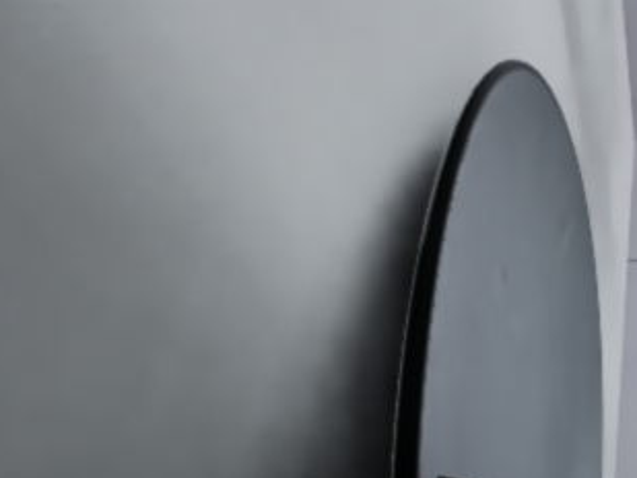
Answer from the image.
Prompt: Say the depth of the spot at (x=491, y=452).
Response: Approximately 5.2 inches.

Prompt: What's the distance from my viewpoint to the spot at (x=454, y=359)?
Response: Approximately 4.4 inches.

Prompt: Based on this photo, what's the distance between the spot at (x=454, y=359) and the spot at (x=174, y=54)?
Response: Approximately 3.5 inches.

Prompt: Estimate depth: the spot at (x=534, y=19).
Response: Approximately 8.6 inches.

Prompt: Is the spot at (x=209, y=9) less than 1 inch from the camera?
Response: No.

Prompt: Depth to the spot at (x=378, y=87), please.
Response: Approximately 4.1 inches.

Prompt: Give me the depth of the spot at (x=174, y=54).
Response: Approximately 2.7 inches.

